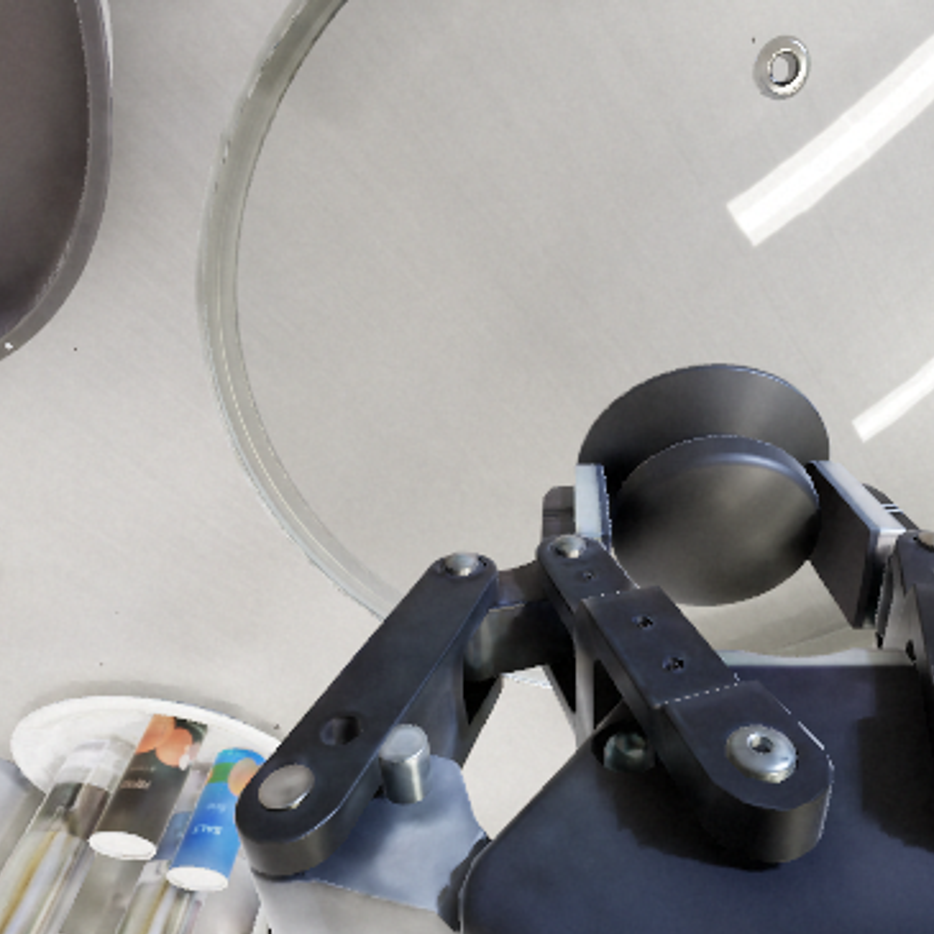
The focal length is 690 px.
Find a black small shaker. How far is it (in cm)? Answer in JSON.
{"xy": [142, 815], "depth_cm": 45.3}
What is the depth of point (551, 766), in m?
0.56
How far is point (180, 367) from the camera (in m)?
0.33
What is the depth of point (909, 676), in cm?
9.1
